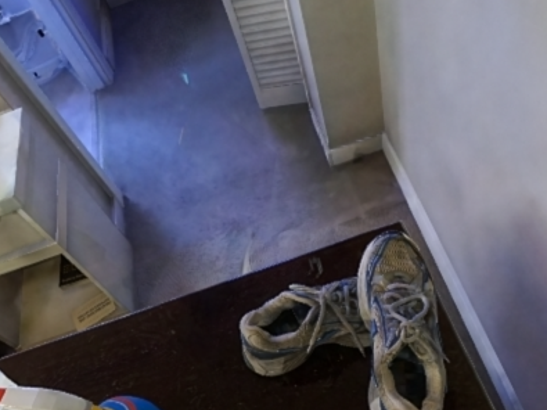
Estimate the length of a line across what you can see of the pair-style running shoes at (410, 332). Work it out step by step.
True size ≈ 8.7 cm
Edge pixels: (371, 337), (438, 330)
Size in pixels = sqrt((438 - 371)^2 + (337 - 330)^2) = 67 px
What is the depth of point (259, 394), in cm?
76.7
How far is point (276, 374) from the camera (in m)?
0.76
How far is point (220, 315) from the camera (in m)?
0.85
